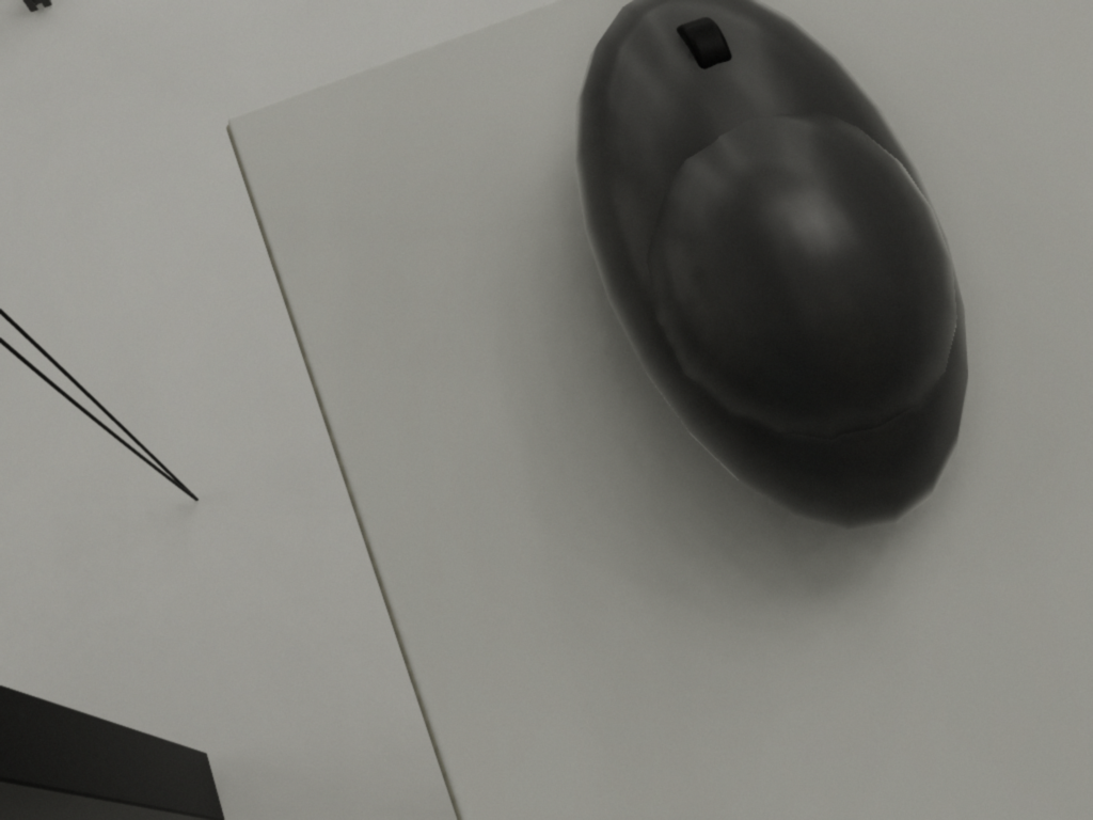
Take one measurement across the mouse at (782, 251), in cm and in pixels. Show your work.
Physical size: about 5.6 cm
Endpoints: (624, 331), (923, 182)
Size in pixels = sqrt((923 - 624)^2 + (331 - 182)^2) = 334 px
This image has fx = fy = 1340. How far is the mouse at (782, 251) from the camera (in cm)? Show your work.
Depth = focal length * physical size / size in pixels = 1340 * 5.6 / 334 = 22.5 cm
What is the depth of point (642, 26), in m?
0.238
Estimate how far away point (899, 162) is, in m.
0.226
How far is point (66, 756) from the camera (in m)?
0.686
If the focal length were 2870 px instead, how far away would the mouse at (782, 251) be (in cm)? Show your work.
Depth = focal length * physical size / size in pixels = 2870 * 5.6 / 334 = 48.1 cm
